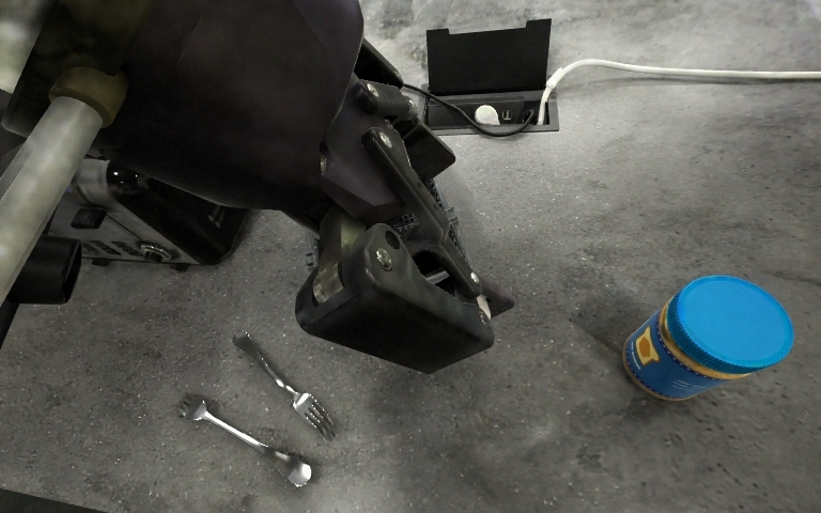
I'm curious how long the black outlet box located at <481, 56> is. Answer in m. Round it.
0.20
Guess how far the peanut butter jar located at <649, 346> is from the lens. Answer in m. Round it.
0.33
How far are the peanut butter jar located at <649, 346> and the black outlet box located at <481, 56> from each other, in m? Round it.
0.52
